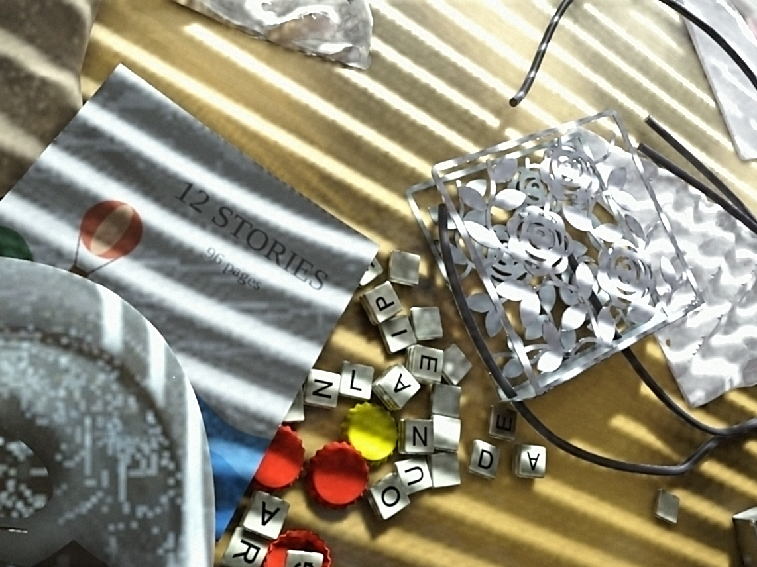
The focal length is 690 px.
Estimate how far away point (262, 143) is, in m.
0.384
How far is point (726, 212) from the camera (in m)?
0.542
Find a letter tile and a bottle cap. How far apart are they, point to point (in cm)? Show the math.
Letter tile: at (241, 556), depth ≈ 33.1 cm
Bottle cap: at (344, 475), depth ≈ 35.8 cm
Difference in the image plane ≈ 5.7 cm
Depth difference = 35.8 − 33.1 = 2.7 cm
Total distance = √(difference in the image plane² + depth difference²) = √(5.7² + 2.7²) = 6.3 cm
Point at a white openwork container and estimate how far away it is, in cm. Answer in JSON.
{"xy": [647, 319], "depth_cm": 43.5}
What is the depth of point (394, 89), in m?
0.433
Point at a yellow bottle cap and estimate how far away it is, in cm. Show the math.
Pixel: (373, 434)
Edges: (348, 412), (392, 451)
Size in the image = √((392 − 348)² + (451 − 412)²) = 59 px
Real size ≈ 3.2 cm
Distance from the camera = focal length × real size / size in the image = 690 × 3.2 / 59 = 37.4 cm
